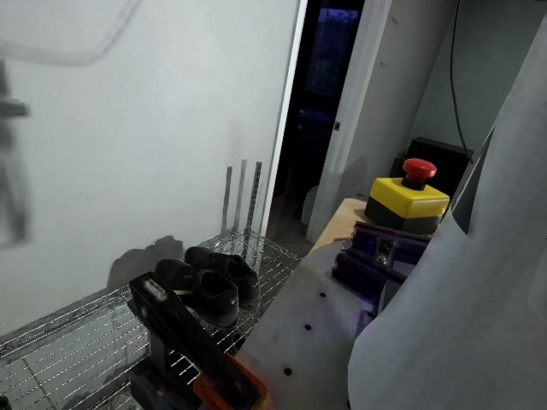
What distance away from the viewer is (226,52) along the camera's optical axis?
3.050 feet

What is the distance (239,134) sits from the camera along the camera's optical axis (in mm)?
1123

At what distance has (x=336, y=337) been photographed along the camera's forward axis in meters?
0.220

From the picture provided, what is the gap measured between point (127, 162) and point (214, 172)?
340mm

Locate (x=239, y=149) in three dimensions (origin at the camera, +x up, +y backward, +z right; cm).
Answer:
(21.2, -115.5, -12.8)

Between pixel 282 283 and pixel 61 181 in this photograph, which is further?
pixel 282 283

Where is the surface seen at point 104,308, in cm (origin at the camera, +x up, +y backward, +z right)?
(-31.2, -91.7, -50.8)

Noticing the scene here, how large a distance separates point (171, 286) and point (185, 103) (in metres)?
0.524

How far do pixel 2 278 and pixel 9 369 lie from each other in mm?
268

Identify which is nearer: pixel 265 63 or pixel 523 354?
pixel 523 354

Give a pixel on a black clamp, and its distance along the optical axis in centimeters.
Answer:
(169, 319), 17.6 centimeters

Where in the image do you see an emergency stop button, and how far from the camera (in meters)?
(389,198), 0.383 meters

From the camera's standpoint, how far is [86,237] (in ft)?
2.571

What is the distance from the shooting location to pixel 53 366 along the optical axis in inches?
33.31

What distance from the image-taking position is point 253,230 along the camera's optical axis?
57.93 inches

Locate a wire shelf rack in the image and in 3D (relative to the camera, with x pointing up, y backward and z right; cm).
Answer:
(6, 404), at (-20.8, -31.8, -27.9)

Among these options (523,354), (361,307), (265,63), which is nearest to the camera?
(523,354)

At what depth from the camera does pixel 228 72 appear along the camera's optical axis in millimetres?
965

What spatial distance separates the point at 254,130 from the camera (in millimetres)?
1183

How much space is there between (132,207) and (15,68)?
1.340 feet
